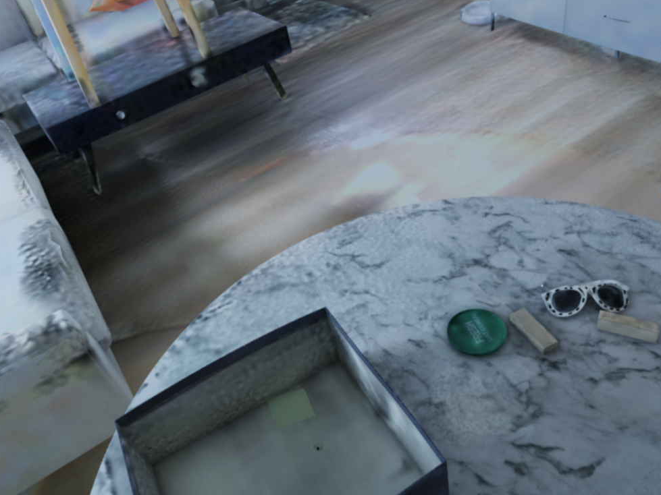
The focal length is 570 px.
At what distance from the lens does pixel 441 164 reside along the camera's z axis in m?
2.434

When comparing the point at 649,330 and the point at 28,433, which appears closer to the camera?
the point at 649,330

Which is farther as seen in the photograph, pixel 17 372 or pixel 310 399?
pixel 17 372

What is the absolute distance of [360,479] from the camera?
2.304ft

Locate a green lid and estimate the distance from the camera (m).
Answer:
(471, 328), 0.840 m

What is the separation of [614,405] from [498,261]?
29.1 cm

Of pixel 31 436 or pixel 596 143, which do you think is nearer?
pixel 31 436

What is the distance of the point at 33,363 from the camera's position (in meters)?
1.282

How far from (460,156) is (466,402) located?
1838 mm

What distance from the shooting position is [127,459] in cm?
65.8

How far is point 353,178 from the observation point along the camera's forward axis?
2.475 metres

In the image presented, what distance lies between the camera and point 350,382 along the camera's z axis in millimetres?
811

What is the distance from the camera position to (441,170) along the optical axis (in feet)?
7.895

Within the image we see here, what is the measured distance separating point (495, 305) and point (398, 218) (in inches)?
10.58

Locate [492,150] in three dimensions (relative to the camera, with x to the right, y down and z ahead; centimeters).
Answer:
(69.5, -41.5, 244.5)

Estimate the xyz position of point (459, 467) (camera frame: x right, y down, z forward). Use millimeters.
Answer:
(157, 268, 695)

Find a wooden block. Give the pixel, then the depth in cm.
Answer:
(637, 327), 76.8 cm

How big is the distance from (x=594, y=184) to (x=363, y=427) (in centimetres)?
177.4

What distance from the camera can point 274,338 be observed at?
76.4cm
